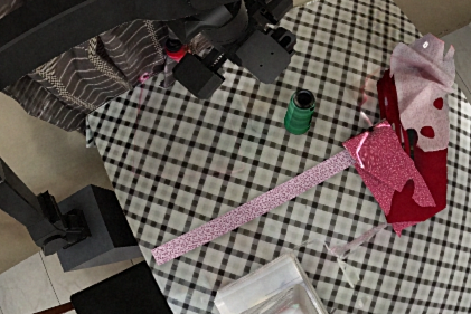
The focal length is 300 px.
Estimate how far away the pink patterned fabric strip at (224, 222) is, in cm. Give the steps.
Actual size ≈ 40.8 cm
Endpoints: (155, 259), (352, 156)
Size in pixels = √((352 − 155)² + (259 − 156)²) = 222 px
Depth = focal length × actual size / size in pixels = 300 × 40.8 / 222 = 55.1 cm
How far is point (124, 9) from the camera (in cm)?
18.3
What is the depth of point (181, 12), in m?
0.207
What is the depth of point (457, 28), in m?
1.369
